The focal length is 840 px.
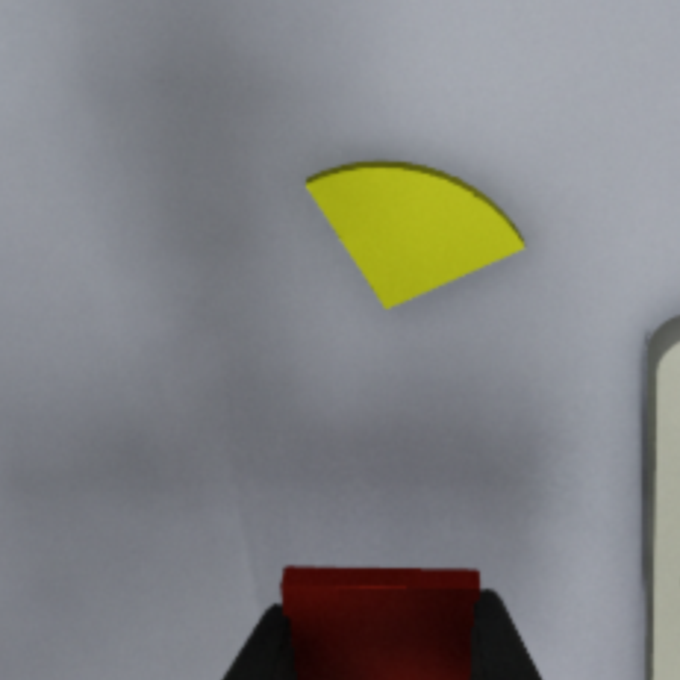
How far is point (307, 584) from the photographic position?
107 millimetres

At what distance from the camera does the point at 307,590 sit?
4.21 inches

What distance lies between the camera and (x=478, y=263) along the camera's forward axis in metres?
0.13

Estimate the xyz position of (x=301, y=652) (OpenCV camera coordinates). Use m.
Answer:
(-0.004, 0.040, 0.114)

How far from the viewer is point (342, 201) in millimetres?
125

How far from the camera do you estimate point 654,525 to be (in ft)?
0.49

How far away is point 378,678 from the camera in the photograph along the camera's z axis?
4.57 inches

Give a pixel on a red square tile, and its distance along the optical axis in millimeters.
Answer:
[392, 637], 111 millimeters

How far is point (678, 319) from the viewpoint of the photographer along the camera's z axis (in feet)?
0.43

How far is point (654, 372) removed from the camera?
0.434 ft

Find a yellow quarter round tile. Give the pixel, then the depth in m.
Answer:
(425, 248), 0.128 m
